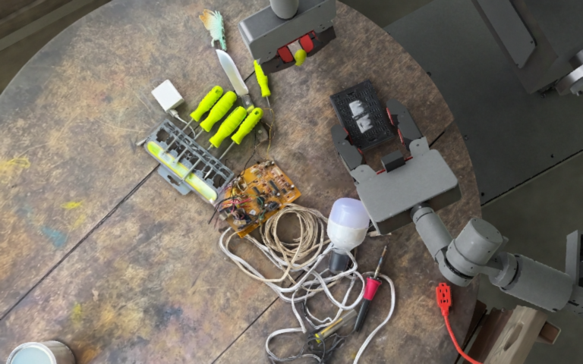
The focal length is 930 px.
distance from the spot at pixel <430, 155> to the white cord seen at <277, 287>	0.43 meters
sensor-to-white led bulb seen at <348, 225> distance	1.88 meters
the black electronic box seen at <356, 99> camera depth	1.98 meters
